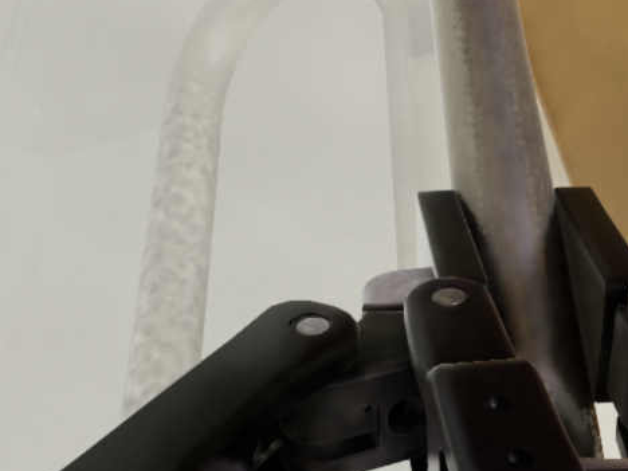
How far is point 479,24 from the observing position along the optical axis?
178mm

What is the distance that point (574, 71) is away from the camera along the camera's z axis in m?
0.663

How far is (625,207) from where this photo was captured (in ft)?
2.666

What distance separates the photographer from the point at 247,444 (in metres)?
0.104

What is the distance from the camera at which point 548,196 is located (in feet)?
0.519

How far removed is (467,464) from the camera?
88 millimetres

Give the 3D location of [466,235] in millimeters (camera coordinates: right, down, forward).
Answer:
(25, 0, 147)

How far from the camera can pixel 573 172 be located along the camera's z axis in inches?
30.38

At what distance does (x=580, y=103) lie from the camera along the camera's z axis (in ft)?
2.276

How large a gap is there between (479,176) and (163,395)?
76 mm

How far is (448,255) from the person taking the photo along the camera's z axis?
141mm

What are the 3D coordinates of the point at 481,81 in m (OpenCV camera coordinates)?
(0.032, -0.029, 0.170)

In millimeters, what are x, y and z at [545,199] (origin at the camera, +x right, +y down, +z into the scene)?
(40, -6, 157)
